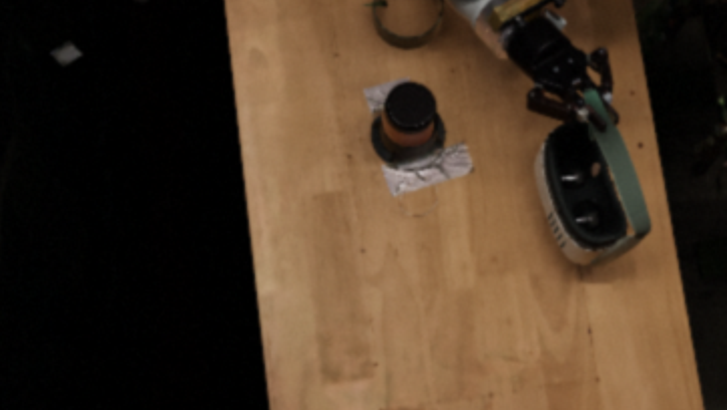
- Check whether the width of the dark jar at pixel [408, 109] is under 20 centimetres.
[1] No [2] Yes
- 2
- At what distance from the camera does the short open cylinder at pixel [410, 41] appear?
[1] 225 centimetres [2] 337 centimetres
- 1
